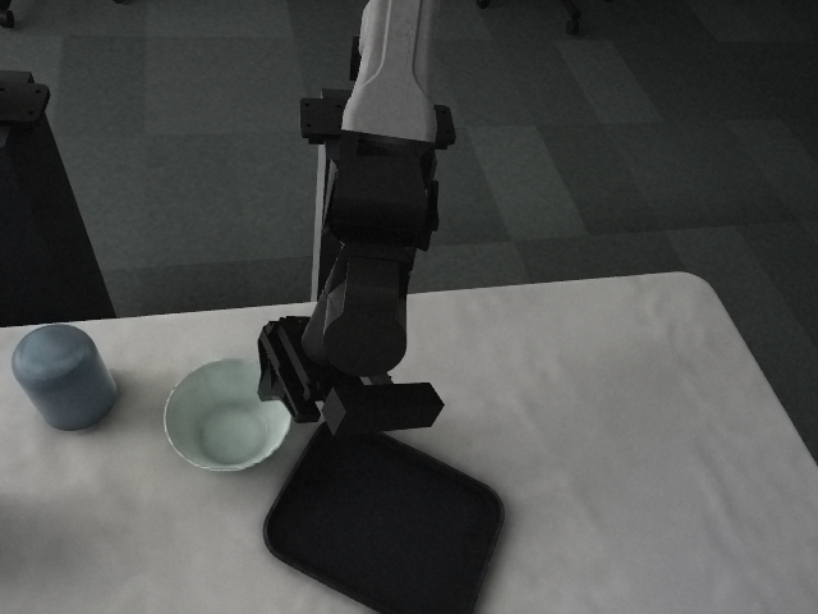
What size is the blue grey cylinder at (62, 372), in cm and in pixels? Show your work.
Actual size ≈ 11.1 cm
Opposite edges: (34, 330), (96, 423)
Size in the image = √((96 - 34)² + (423 - 330)²) = 112 px
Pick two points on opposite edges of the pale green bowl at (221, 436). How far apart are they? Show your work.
Actual size ≈ 10.9 cm
Opposite edges: (194, 369), (252, 465)
Size in the image = √((252 - 194)² + (465 - 369)²) = 112 px
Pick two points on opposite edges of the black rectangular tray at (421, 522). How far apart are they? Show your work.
Actual size ≈ 20.6 cm
Opposite edges: (289, 476), (485, 574)
Size in the image = √((485 - 289)² + (574 - 476)²) = 219 px
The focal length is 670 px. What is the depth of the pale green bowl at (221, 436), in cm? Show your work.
Depth = focal length × actual size / size in the image = 670 × 10.9 / 112 = 65.2 cm
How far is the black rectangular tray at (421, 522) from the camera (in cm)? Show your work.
Depth = focal length × actual size / size in the image = 670 × 20.6 / 219 = 63.0 cm
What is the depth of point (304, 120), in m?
0.84
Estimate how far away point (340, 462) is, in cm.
66.8
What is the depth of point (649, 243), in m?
1.99
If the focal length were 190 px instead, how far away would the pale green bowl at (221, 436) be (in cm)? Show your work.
Depth = focal length × actual size / size in the image = 190 × 10.9 / 112 = 18.5 cm
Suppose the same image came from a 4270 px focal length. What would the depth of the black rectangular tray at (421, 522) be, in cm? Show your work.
Depth = focal length × actual size / size in the image = 4270 × 20.6 / 219 = 401.7 cm
